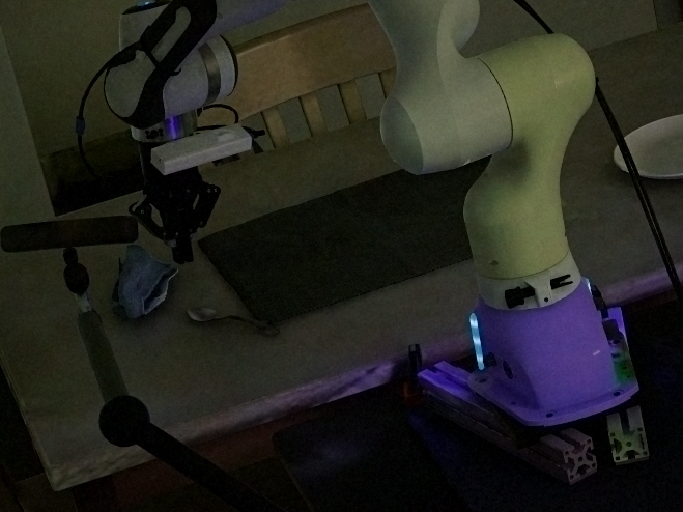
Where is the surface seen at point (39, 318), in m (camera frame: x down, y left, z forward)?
(0.084, 0.404, 4.085)

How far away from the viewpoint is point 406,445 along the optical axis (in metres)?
3.601

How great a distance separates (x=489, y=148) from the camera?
338.9 cm

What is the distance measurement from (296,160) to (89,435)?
772mm

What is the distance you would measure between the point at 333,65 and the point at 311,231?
1.482ft

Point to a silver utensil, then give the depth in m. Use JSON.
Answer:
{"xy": [209, 316], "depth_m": 3.967}

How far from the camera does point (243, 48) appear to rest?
4.470m

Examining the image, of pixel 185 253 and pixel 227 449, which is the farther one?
pixel 185 253

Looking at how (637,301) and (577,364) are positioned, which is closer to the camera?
(577,364)

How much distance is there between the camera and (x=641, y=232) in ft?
12.863

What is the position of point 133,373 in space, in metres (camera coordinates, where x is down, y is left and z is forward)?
(0.150, 0.265, 3.874)

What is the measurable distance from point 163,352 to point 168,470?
197mm

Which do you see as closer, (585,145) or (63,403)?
(63,403)

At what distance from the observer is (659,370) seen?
141.83 inches

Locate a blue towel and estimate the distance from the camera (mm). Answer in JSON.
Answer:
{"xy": [144, 293], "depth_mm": 4023}

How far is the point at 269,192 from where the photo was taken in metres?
4.299

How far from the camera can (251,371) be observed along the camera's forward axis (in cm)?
380.6

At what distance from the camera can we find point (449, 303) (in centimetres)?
385.8

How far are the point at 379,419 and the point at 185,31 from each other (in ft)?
1.769
